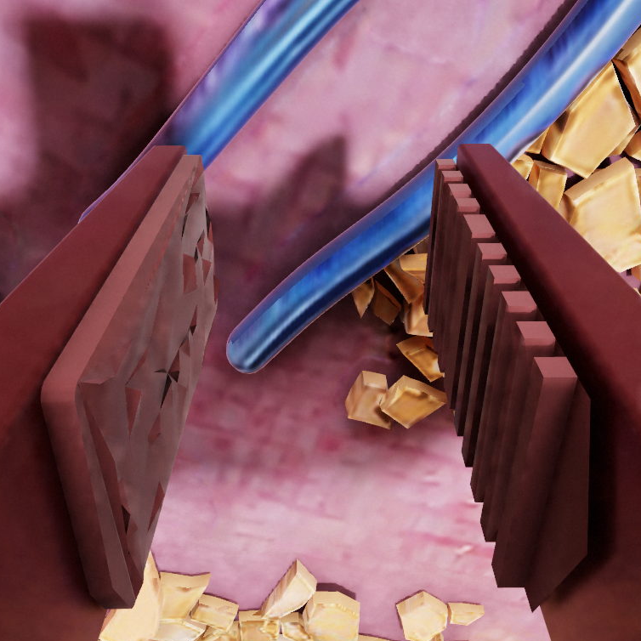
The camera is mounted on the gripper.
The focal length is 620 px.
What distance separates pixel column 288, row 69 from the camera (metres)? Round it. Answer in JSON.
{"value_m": 0.11}
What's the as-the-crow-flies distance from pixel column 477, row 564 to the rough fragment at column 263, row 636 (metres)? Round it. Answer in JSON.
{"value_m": 0.07}
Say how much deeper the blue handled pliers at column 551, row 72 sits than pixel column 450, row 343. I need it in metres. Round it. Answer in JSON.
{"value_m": 0.05}
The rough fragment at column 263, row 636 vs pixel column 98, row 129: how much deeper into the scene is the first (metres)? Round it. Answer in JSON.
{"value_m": 0.07}
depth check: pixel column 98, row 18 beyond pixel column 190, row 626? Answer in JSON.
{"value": false}
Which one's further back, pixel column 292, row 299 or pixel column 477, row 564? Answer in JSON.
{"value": "pixel column 477, row 564"}
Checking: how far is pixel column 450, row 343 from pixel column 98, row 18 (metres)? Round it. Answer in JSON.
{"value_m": 0.09}
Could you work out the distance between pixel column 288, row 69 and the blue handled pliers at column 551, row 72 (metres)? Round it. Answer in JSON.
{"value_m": 0.05}
